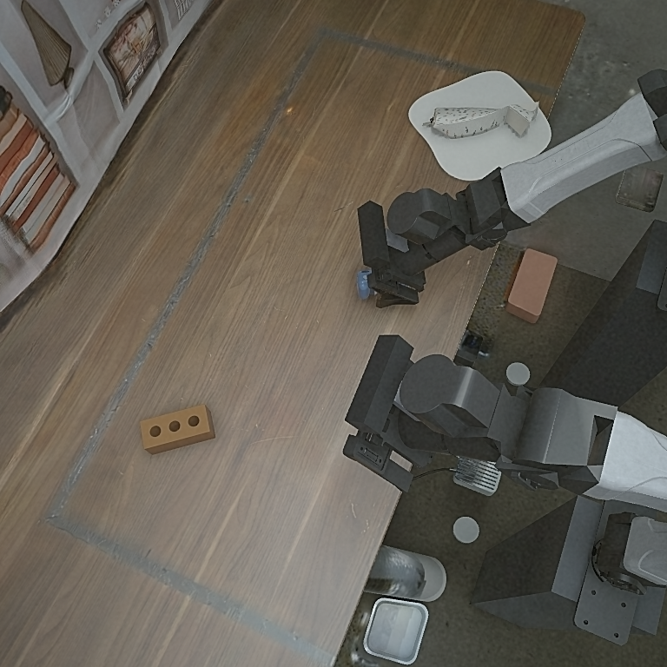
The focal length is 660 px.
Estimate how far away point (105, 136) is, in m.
1.168
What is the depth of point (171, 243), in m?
1.156
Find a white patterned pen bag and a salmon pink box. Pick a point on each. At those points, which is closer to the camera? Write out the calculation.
White patterned pen bag: pixel (487, 117), depth ≈ 116.8 cm
Salmon pink box: pixel (536, 267), depth ≈ 199.7 cm
Depths: 116.8 < 199.7
Closer: white patterned pen bag
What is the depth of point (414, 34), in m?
1.317
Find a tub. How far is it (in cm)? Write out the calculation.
Pixel: (395, 623)
Edges: (369, 621), (422, 636)
Span in the image = √((422 - 369)² + (636 - 621)²) = 55 px
Physical span ≈ 13.2 cm
Depth = focal length × physical span / span in the image = 660 × 13.2 / 55 = 158.4 cm
